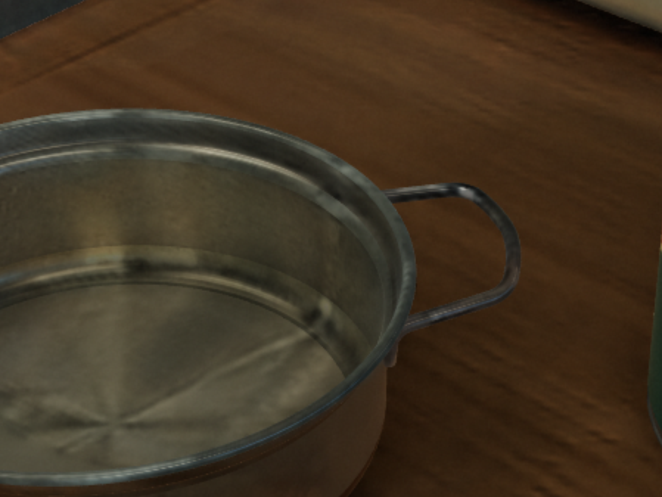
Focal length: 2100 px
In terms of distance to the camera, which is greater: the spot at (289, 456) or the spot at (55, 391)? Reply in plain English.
Between the spot at (55, 391) and the spot at (289, 456), the one that lies farther from the camera is the spot at (55, 391).
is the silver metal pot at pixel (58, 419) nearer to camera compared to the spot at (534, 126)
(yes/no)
Yes
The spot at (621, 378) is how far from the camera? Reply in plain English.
Relative to the camera, the spot at (621, 378) sits at a depth of 0.350 metres.
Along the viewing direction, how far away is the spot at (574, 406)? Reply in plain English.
Measured from the camera, the spot at (574, 406) is 0.344 metres away.
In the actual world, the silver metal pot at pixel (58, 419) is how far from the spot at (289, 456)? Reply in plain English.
The distance of the silver metal pot at pixel (58, 419) from the spot at (289, 456) is about 0.056 metres.
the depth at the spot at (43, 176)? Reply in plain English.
The spot at (43, 176) lies at roughly 0.364 metres from the camera.
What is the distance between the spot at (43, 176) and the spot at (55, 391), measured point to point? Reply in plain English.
A straight line from the spot at (43, 176) to the spot at (55, 391) would be 0.039 metres long.
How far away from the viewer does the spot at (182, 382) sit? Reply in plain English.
Along the camera's viewing axis, the spot at (182, 382) is 0.349 metres out.
